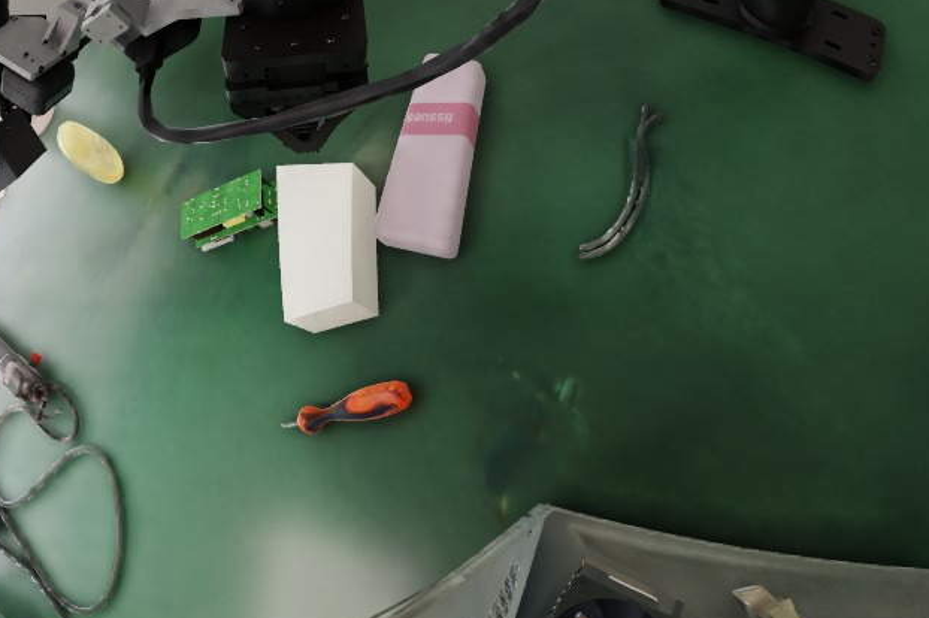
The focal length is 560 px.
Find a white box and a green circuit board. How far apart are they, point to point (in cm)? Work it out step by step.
White box: at (311, 293), depth ≈ 36.0 cm
Green circuit board: at (233, 199), depth ≈ 41.3 cm
Offset in the image plane ≈ 11.5 cm
Depth offset = 41.3 - 36.0 = 5.3 cm
Straight-line distance = √(offset in the image plane² + depth offset²) = √(11.5² + 5.3²) = 12.7 cm
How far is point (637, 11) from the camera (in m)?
0.438
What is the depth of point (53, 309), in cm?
47.2
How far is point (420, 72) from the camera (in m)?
0.166
